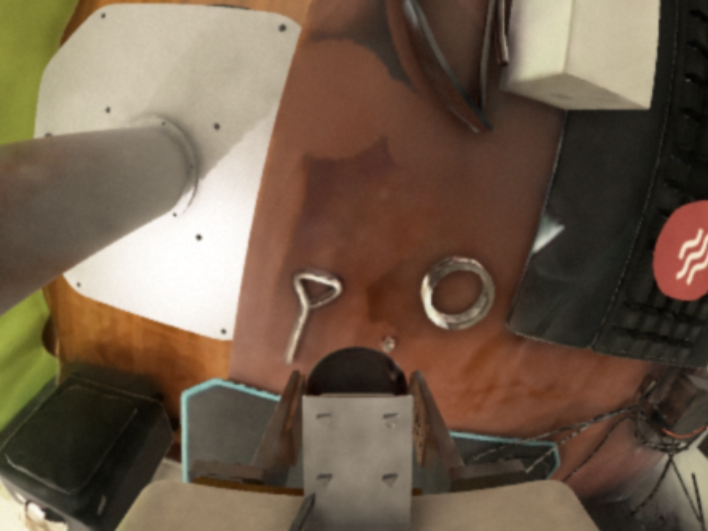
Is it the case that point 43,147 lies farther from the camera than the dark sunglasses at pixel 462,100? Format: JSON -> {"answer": true}
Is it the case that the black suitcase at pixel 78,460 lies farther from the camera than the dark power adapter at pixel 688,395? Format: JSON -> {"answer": true}
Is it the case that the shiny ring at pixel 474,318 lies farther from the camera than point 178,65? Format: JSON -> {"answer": false}
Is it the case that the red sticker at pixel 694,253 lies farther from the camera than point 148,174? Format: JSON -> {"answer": false}
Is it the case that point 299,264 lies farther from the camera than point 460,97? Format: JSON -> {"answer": true}
